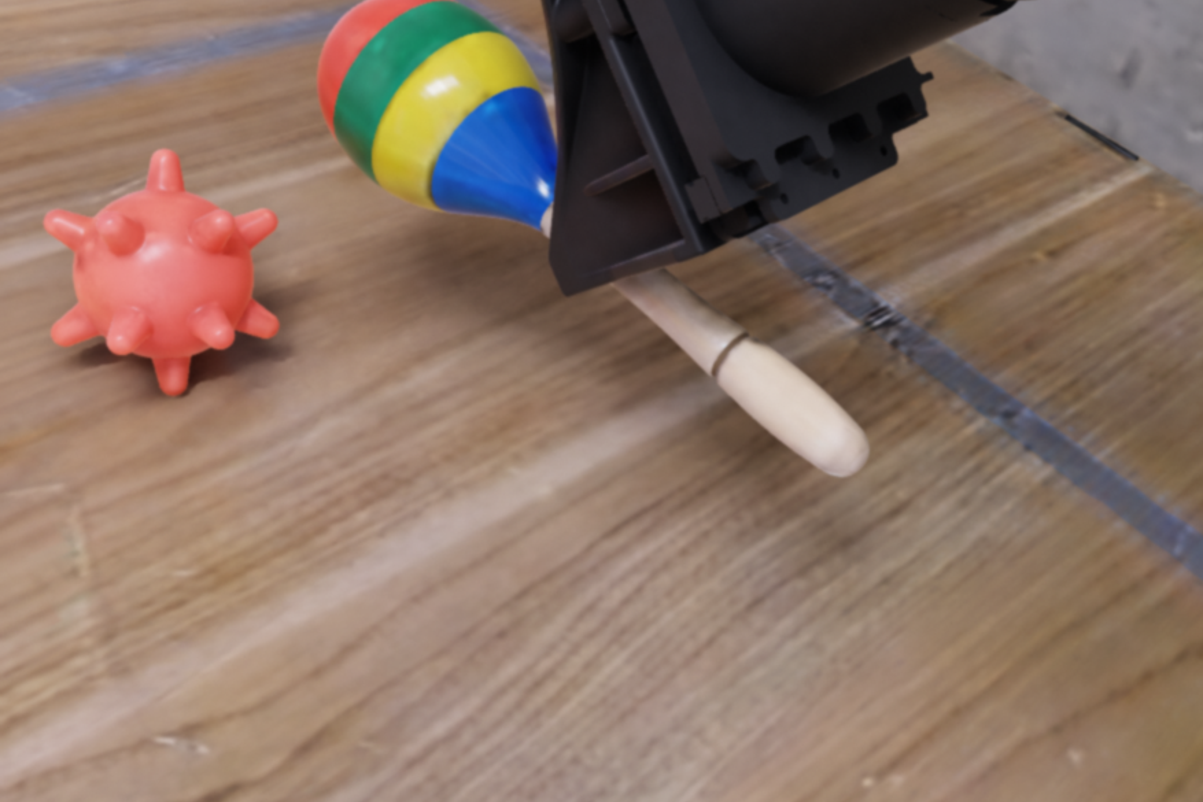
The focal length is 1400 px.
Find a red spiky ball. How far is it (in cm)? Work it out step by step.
Pixel: (185, 247)
Endpoints: (52, 338), (274, 213)
Size in the image = √((274 − 52)² + (338 − 213)²) = 255 px
Physical size ≈ 7.3 cm
Depth = focal length × physical size ÷ size in the image = 1400 × 7.3 ÷ 255 = 40.1 cm
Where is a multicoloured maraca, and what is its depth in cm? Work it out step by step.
Pixel: (435, 96)
Endpoints: (317, 74), (552, 130)
Size in the image = √((552 − 317)² + (130 − 74)²) = 242 px
Physical size ≈ 6.8 cm
Depth = focal length × physical size ÷ size in the image = 1400 × 6.8 ÷ 242 = 39.3 cm
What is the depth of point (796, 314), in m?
0.53
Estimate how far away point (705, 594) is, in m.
0.42
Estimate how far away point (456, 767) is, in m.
0.35
